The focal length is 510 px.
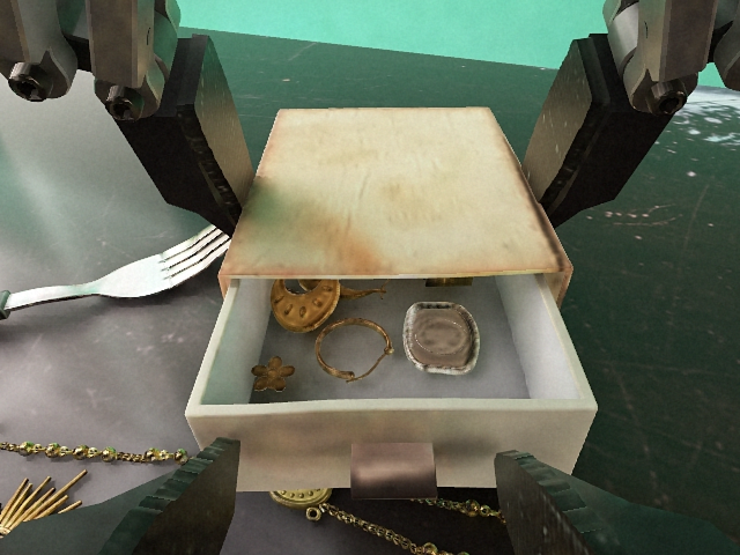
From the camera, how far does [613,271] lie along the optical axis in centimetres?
18.2

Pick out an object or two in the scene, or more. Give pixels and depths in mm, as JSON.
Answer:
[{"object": "gold eye pendant necklace", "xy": [9, 517], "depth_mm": 114}, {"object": "gold rosary necklace", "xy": [286, 500], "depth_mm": 116}, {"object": "oval disc", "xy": [431, 337], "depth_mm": 121}, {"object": "gold crescent earring", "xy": [298, 316], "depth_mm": 123}, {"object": "cream box sleeve", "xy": [422, 160], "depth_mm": 138}, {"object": "grey handled fork", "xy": [139, 278], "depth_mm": 176}]

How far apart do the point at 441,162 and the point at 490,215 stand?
0.092 feet

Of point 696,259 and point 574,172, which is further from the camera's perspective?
point 696,259

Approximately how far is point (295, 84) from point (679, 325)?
26.6 centimetres

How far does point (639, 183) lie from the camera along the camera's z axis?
0.230 metres

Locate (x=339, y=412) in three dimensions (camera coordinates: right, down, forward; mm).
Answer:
(-5, 21, 81)

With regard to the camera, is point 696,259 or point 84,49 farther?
point 696,259

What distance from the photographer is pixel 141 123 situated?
9.0cm

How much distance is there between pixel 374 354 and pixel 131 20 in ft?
0.268

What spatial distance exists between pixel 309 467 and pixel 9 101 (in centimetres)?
34.0

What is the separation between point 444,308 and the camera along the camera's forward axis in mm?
128

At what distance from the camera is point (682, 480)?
12.1 centimetres

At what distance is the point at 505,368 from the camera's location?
0.116 meters

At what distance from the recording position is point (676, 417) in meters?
0.135

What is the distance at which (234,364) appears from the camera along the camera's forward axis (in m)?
0.100

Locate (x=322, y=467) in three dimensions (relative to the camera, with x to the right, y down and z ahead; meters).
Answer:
(-0.009, 0.034, 0.091)

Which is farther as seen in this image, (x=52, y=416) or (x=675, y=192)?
(x=675, y=192)
